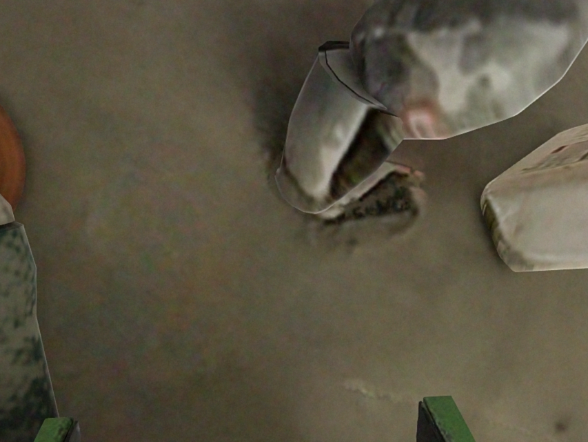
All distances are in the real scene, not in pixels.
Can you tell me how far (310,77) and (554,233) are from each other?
0.991ft

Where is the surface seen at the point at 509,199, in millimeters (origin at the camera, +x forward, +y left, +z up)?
(544, -211, 21)

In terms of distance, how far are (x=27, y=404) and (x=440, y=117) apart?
0.273 meters

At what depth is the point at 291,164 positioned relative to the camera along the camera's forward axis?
1.308 feet

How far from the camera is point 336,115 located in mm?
351

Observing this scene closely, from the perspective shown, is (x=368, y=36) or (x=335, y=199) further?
(x=335, y=199)

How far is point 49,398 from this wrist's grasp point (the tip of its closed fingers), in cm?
15.1

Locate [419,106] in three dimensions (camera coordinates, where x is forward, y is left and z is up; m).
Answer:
(0.332, -0.075, 0.069)

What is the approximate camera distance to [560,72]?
1.072 ft

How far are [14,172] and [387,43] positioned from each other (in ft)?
0.759

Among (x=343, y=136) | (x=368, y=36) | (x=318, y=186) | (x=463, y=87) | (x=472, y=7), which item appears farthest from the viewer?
(x=318, y=186)

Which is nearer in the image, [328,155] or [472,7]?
[472,7]

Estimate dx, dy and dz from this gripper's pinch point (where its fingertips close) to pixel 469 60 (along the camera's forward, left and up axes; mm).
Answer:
(147, -108, 141)

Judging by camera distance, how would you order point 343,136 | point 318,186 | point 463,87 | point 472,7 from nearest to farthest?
point 472,7
point 463,87
point 343,136
point 318,186

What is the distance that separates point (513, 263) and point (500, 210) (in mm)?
59

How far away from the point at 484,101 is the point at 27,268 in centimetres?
26.0

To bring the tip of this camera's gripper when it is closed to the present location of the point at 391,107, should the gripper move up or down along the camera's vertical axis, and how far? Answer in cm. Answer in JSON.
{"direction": "up", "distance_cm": 12.4}

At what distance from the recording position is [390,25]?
1.059ft

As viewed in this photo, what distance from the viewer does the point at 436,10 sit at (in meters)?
0.304

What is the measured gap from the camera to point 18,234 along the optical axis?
243 millimetres

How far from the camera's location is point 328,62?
354mm

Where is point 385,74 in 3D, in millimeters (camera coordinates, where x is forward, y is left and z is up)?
(331, -55, 88)

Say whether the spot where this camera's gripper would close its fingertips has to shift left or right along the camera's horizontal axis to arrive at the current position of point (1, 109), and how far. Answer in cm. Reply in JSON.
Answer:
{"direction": "left", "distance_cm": 15.6}

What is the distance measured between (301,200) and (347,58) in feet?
0.358

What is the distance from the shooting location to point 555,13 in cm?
29.3

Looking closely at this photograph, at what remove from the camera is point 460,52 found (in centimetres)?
30.2

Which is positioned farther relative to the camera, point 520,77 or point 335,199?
point 335,199
